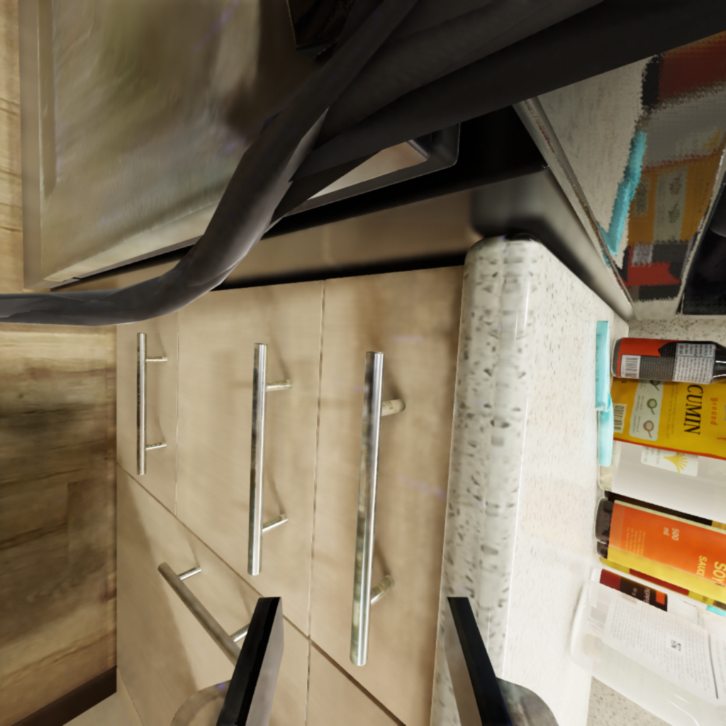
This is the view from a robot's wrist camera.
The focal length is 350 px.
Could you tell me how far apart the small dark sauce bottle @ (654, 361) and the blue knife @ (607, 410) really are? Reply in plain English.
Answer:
The distance from the small dark sauce bottle @ (654, 361) to the blue knife @ (607, 410) is 0.115 m.
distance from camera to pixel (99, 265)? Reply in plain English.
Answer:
Along the camera's viewing axis, pixel (99, 265) is 0.321 m out.
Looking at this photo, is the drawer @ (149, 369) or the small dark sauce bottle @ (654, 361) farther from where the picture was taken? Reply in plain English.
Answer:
Of the drawer @ (149, 369) and the small dark sauce bottle @ (654, 361), the one sitting further away is the drawer.
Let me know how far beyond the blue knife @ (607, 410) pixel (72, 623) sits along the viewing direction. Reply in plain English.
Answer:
The depth of pixel (72, 623) minus the depth of the blue knife @ (607, 410) comes out to 0.396 m.
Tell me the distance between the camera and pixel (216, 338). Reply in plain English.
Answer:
The range from the camera to pixel (216, 338) is 0.406 m.
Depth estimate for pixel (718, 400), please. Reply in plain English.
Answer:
In camera coordinates, pixel (718, 400) has a depth of 0.393 m.
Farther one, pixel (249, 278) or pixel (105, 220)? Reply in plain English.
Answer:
Between pixel (249, 278) and pixel (105, 220), the more distant from the lens is pixel (249, 278).
